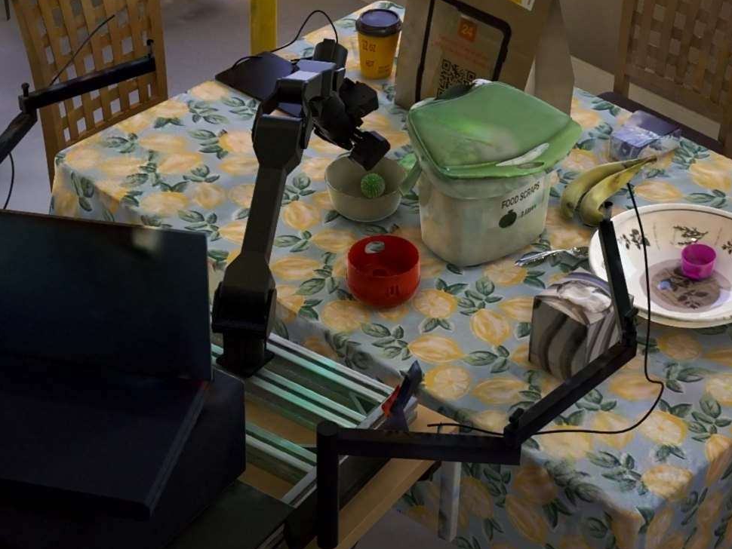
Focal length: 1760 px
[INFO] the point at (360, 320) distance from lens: 2.89 meters
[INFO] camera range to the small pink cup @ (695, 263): 3.01 meters
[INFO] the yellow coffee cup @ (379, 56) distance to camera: 3.48 meters
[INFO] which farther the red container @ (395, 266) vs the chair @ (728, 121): the chair
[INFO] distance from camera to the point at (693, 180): 3.24 meters
